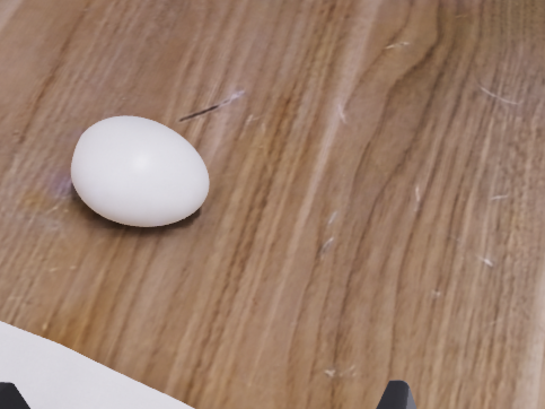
I'm wondering whether the white egg is less wide than 0.03m.
1. Yes
2. No
Answer: 2. No
The white egg — depth?
1. 0.463m
2. 1.465m
3. 0.824m
Answer: 1. 0.463m
